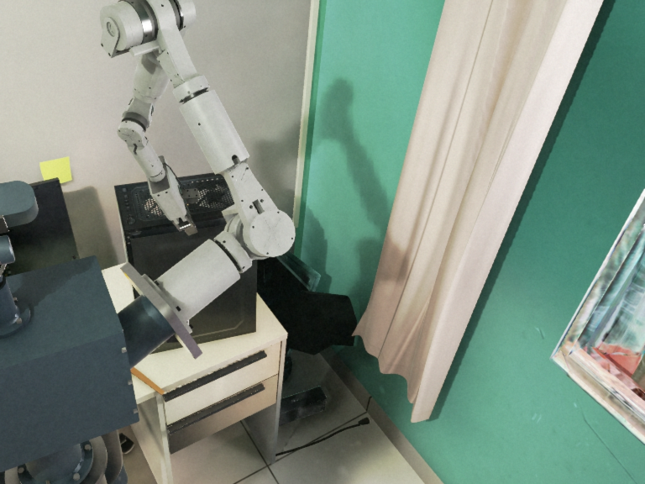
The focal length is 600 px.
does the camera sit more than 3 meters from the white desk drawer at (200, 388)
No.

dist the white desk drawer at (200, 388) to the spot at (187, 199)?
0.62 meters.

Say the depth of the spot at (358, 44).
1.75 meters.

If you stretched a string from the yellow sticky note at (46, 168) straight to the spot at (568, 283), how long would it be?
1.37 meters.

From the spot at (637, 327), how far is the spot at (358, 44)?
1.07 meters.

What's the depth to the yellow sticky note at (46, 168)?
1.63 meters.

